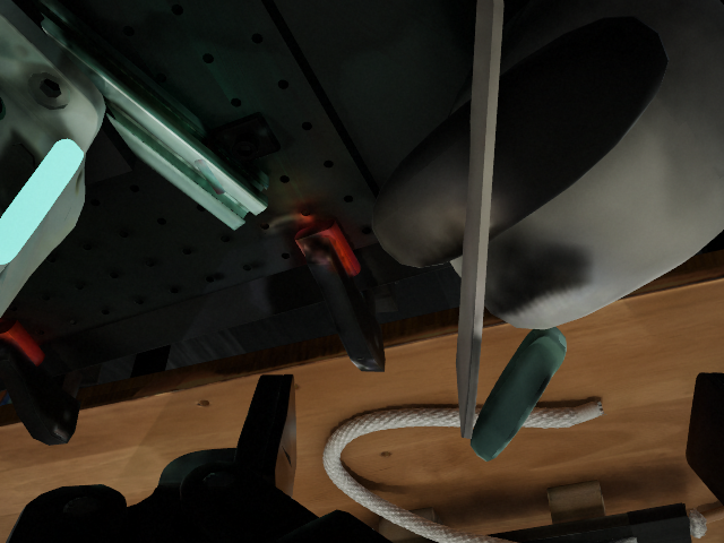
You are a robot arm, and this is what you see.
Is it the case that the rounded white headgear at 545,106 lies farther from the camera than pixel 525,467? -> nope
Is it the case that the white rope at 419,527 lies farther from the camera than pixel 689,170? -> yep
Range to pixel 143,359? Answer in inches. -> 55.8 in
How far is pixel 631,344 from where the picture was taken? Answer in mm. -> 564 mm
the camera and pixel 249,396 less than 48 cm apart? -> nope
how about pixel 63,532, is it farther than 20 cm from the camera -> nope
